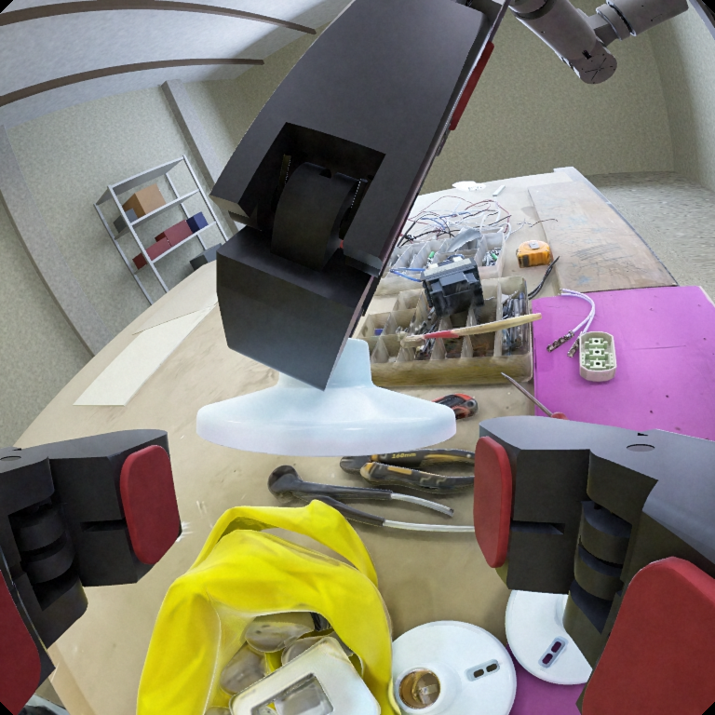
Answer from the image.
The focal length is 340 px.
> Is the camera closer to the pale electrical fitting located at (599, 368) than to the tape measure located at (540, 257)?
Yes
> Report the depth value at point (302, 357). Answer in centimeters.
10.1
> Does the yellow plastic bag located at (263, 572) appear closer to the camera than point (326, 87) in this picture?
No
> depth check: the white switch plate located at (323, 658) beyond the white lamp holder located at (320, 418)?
Yes
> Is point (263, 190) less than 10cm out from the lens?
Yes
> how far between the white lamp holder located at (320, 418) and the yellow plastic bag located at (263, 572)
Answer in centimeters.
12.3
